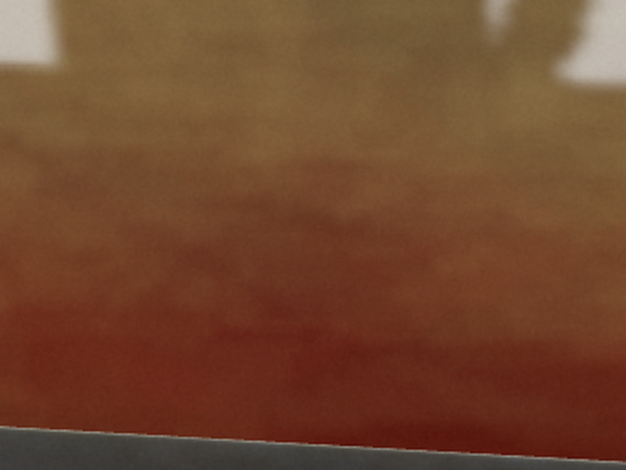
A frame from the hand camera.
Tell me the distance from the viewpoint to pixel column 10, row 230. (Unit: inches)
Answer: roughly 6.3 inches
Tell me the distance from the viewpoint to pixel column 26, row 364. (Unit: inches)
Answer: roughly 7.9 inches
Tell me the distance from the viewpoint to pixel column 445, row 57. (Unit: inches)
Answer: roughly 4.7 inches
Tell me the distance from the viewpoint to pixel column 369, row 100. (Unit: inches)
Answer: roughly 5.0 inches
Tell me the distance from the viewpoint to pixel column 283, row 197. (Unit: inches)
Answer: roughly 5.7 inches
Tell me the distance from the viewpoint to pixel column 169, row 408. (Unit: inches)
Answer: roughly 8.3 inches
